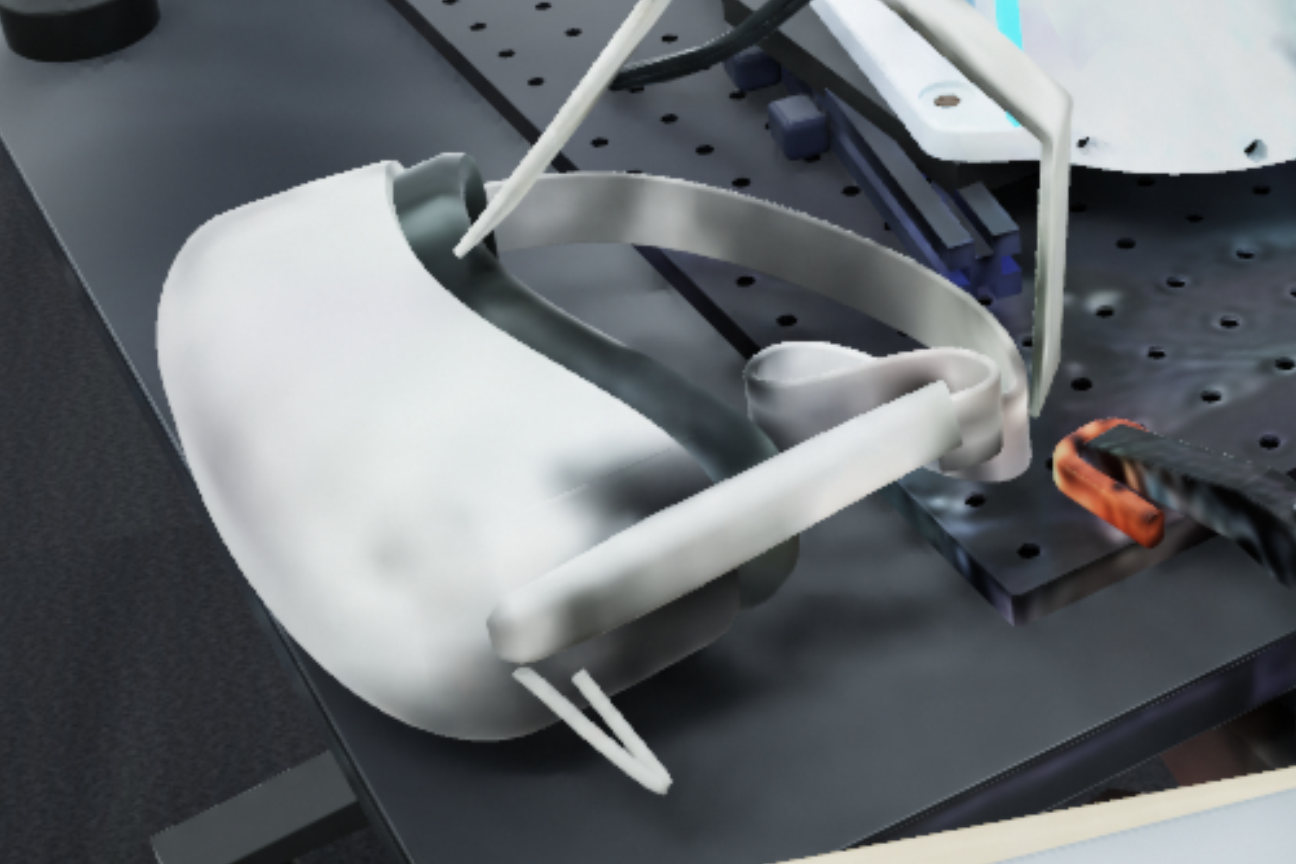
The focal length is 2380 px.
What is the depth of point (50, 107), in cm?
83.7
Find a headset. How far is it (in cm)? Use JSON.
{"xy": [376, 319], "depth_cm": 55.4}
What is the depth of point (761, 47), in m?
0.782
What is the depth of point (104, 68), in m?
0.858
